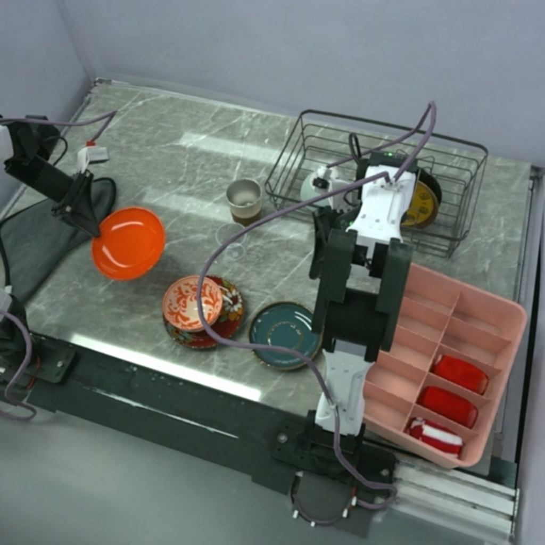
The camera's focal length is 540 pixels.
Input: 200 cm: is the black wire dish rack at (446,137) farther than that from the camera?
Output: no
Input: Check which of point (28,13) and the orange plate at (122,247) is farther from the camera.
Output: Farther: point (28,13)
Input: Compute the depth of point (243,118) in camera coordinates.
Output: 134.5 cm.
Input: Does point (543,369) fall at a range of less than 41 cm from the camera?
Output: no
Input: depth of point (434,279)
Output: 99.1 cm or so.
